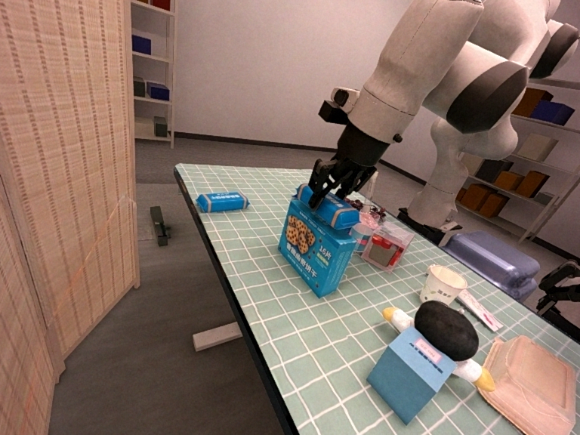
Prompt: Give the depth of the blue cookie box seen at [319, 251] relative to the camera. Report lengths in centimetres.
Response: 50.8cm

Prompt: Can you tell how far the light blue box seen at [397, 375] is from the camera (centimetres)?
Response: 35.4cm

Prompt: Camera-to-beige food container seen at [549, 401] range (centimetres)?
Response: 37.9cm

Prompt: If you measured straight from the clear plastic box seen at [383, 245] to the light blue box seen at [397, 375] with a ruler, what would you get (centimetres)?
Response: 33.8cm

